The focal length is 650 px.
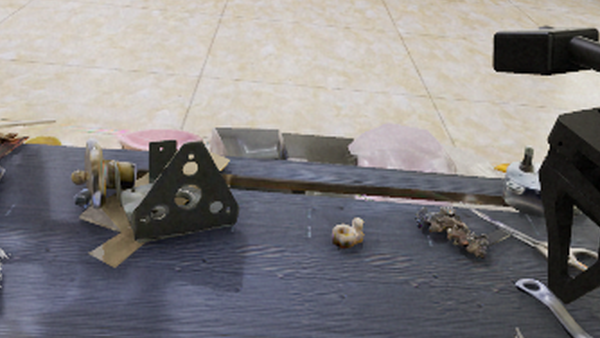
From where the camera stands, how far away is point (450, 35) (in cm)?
184.6

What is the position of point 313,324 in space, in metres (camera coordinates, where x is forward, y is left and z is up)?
(0.348, -0.007, -0.083)

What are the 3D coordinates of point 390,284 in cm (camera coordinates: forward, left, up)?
(38.4, -5.4, -6.9)

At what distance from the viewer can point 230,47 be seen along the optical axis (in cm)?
155.4

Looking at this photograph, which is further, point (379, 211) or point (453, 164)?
point (453, 164)

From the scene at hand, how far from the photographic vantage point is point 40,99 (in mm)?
1190

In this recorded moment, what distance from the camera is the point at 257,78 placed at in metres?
1.39

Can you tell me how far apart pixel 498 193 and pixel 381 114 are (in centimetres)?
79.5

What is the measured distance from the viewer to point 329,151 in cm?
101.4

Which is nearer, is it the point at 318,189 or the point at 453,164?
the point at 318,189

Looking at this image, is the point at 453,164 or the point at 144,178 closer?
the point at 144,178

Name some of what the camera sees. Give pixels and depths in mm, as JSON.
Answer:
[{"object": "yellowish mechanical component", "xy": [105, 178], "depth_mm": 427}, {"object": "dark grey metal bracket", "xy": [189, 216], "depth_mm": 402}]

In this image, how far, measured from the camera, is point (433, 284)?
38.7 centimetres

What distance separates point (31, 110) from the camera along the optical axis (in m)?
1.15

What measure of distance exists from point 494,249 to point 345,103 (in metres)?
0.91

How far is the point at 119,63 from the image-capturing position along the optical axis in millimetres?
1388

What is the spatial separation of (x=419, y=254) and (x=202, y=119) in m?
0.82

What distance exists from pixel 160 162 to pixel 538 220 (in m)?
0.27
